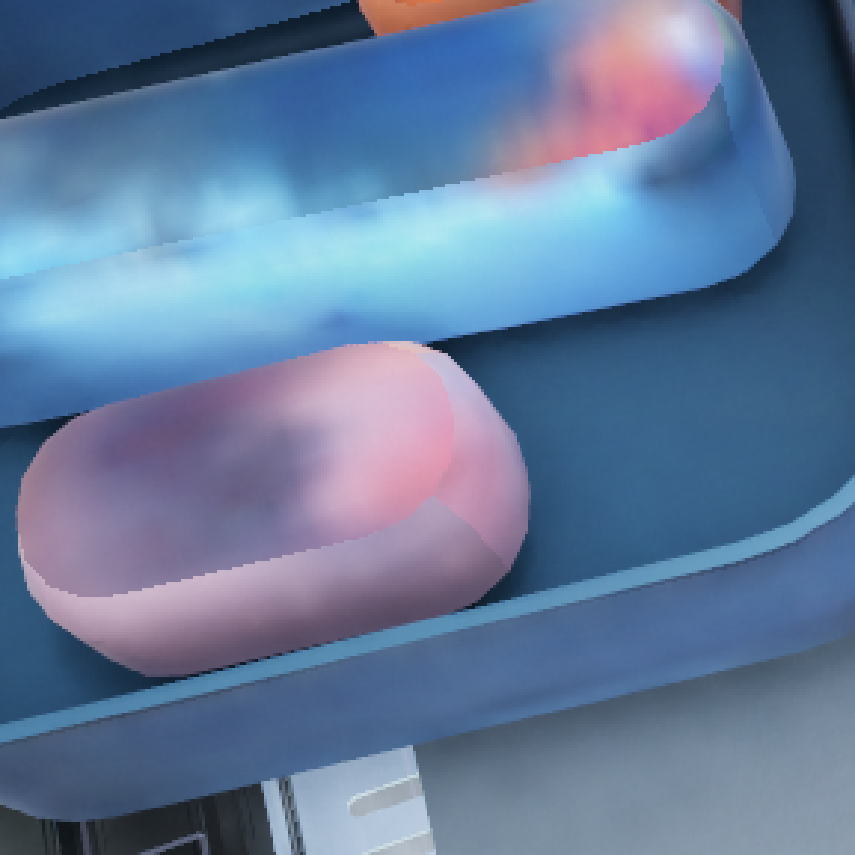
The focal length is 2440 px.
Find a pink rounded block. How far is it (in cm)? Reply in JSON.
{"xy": [428, 470], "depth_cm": 42.2}
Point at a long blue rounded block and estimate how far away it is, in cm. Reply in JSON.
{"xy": [417, 241], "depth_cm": 44.0}
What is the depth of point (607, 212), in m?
0.438
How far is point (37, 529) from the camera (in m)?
0.434
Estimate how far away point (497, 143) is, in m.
0.430
